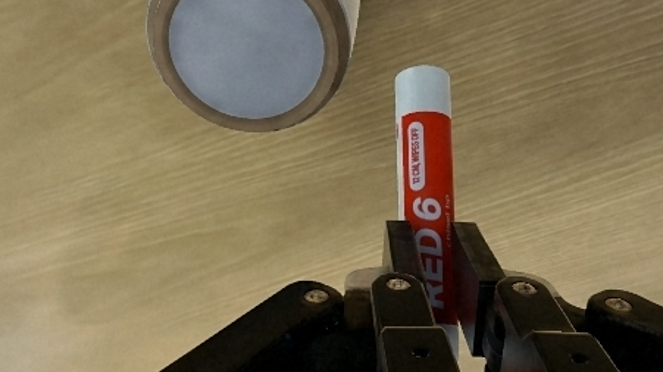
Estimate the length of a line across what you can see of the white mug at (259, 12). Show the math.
Physical size ~ 8.1 cm
Edges: (147, 12), (358, 12)
Apparent size = 358 - 147 = 211 px
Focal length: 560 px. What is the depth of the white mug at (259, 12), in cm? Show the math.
Distance = focal length * physical size / apparent size = 560 * 8.1 / 211 = 21.5 cm
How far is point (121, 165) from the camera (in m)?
0.395
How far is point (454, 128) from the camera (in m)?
0.371
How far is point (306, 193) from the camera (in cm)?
40.5
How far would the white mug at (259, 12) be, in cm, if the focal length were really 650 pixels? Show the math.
Distance = focal length * physical size / apparent size = 650 * 8.1 / 211 = 25.0 cm
